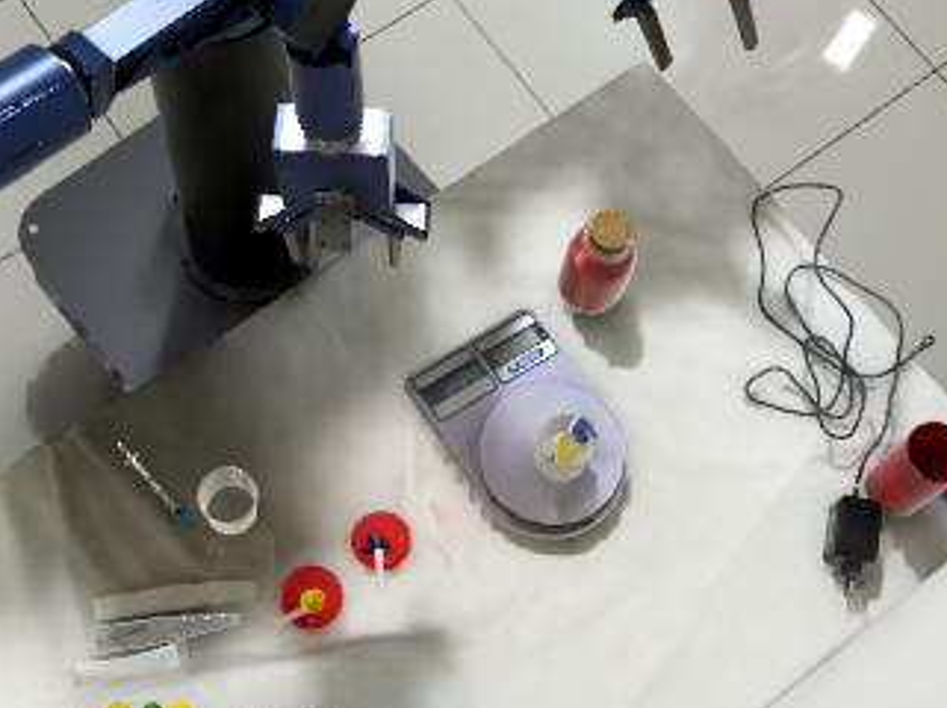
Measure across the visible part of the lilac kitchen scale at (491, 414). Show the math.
Actual span ≈ 22.9 cm
Opposite edges: (466, 340), (592, 525)
Span in the image = √((592 - 466)² + (525 - 340)²) = 224 px
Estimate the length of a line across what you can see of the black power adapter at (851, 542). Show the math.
Actual span ≈ 10.4 cm
Opposite edges: (845, 595), (858, 489)
Span in the image = √((858 - 845)² + (595 - 489)²) = 107 px
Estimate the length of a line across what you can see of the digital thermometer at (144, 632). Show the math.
Actual span ≈ 13.8 cm
Opposite edges: (91, 641), (238, 619)
Span in the image = √((238 - 91)² + (641 - 619)²) = 149 px
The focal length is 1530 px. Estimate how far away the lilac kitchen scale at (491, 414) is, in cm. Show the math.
Distance = focal length · actual span / span in the image = 1530 · 22.9 / 224 = 156.4 cm
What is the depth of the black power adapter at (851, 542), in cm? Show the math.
Distance = focal length · actual span / span in the image = 1530 · 10.4 / 107 = 148.7 cm
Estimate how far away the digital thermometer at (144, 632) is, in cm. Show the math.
Distance = focal length · actual span / span in the image = 1530 · 13.8 / 149 = 141.7 cm
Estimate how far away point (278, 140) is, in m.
1.068
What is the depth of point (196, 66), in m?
1.472
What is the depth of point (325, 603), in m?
1.471
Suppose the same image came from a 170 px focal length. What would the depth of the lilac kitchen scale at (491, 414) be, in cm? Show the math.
Distance = focal length · actual span / span in the image = 170 · 22.9 / 224 = 17.4 cm
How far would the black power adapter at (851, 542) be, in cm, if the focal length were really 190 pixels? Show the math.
Distance = focal length · actual span / span in the image = 190 · 10.4 / 107 = 18.5 cm
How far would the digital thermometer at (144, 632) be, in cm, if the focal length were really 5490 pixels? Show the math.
Distance = focal length · actual span / span in the image = 5490 · 13.8 / 149 = 508.5 cm
